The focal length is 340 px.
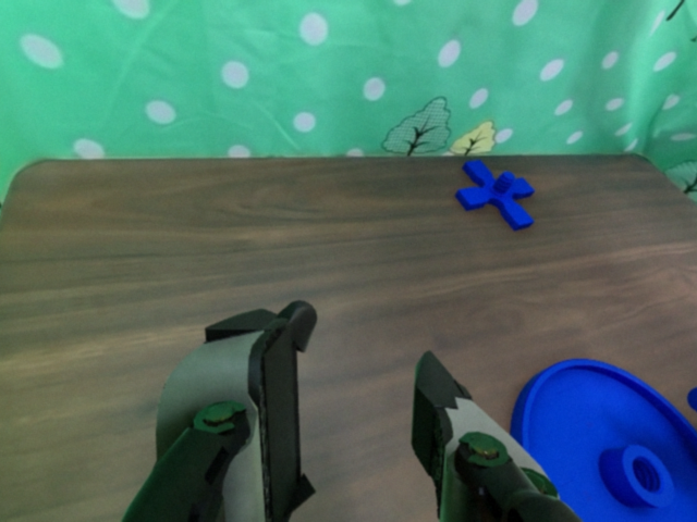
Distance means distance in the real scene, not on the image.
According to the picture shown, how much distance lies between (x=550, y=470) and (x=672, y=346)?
0.837 feet

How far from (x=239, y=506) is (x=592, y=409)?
377 mm

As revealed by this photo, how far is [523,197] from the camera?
0.503 meters

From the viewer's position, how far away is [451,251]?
0.413m

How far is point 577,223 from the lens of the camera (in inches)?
19.59

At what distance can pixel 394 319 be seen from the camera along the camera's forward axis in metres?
0.344

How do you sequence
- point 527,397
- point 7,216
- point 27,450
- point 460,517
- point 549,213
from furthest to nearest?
point 549,213
point 7,216
point 527,397
point 27,450
point 460,517

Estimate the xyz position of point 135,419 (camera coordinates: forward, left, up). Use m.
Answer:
(0.253, 0.156, -0.116)

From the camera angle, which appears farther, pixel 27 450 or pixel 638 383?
pixel 638 383

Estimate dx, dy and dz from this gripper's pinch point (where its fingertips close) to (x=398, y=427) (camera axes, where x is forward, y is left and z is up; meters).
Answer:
(0.166, -0.037, -0.100)

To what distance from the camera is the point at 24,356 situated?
0.263 m

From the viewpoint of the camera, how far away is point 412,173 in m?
0.487

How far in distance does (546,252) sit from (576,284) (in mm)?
53

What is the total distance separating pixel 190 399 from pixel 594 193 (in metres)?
0.669

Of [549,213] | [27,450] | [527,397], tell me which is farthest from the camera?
[549,213]

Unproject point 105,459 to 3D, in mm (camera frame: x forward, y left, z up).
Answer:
(237, 166, -136)

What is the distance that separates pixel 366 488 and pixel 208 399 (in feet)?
0.780

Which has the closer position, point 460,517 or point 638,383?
point 460,517

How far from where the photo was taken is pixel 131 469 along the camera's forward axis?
0.775 ft

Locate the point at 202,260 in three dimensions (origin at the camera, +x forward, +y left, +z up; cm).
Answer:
(33.9, 14.4, 0.1)

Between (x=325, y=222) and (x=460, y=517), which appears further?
(x=325, y=222)

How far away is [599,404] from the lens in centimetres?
32.6

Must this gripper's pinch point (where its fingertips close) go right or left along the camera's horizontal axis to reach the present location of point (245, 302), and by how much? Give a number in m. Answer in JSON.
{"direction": "left", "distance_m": 0.101}

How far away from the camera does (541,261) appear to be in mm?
435

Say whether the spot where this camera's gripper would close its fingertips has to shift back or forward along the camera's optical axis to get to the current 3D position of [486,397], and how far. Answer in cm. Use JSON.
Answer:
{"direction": "forward", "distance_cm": 19.6}

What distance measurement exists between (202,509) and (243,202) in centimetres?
37.3

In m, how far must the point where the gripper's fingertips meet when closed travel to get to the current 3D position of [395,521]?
0.200
